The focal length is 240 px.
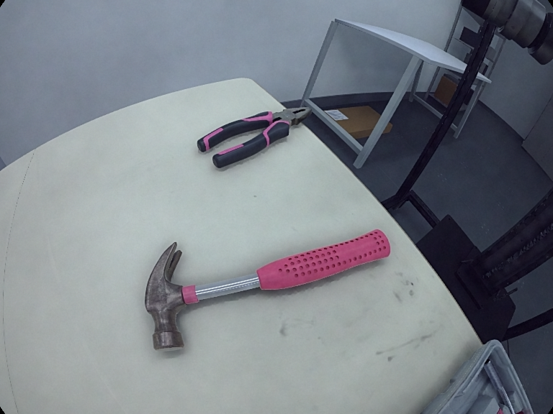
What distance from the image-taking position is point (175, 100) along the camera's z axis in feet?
1.011

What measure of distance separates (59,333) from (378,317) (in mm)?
248

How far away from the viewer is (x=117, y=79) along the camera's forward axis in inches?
35.15

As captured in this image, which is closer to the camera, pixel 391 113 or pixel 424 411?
pixel 424 411

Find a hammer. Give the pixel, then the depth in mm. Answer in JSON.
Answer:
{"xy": [166, 303], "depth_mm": 126}

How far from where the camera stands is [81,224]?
169mm

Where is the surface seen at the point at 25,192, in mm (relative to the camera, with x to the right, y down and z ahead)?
(-327, -19, 180)

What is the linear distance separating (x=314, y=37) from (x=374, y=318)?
163.6 centimetres

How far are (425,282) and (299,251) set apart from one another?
11.4 centimetres

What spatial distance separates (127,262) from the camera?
0.510 ft

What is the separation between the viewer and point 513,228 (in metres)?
0.403

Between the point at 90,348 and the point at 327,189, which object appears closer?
the point at 90,348

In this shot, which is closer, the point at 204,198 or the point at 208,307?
the point at 208,307

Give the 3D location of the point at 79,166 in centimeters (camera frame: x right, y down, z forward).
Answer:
(-24.0, -4.9, 21.3)

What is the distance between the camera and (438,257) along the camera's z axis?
2.042 feet

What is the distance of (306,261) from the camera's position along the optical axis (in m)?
0.155

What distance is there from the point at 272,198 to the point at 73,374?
0.734 feet

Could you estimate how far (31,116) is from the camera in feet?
2.258
